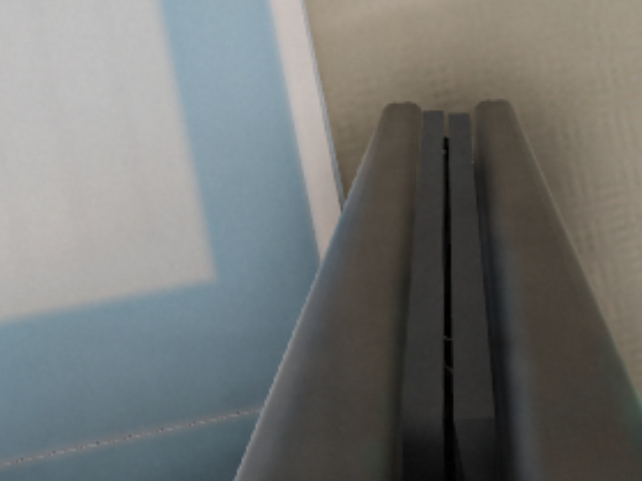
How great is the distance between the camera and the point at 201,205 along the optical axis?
0.093 meters

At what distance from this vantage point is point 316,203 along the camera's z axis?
93 mm

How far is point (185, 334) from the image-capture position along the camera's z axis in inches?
3.74

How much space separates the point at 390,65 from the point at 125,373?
0.139 ft

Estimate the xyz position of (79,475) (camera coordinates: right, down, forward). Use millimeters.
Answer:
(-24, 24, 97)

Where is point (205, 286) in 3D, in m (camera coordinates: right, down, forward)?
(-0.012, 0.005, 0.094)

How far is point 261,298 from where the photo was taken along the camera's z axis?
0.094 metres

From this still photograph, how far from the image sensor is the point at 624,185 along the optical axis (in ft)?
0.307

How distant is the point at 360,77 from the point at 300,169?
0.012 meters

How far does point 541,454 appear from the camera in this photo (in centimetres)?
3.7

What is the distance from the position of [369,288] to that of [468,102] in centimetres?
4.7

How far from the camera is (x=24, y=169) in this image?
93mm

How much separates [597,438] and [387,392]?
10 mm

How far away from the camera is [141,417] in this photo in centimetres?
9.6

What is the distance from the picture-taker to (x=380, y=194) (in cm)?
6.5

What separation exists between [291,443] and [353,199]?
1.09 inches

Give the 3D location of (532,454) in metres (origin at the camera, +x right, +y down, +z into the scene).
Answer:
(0.009, 0.009, 0.037)
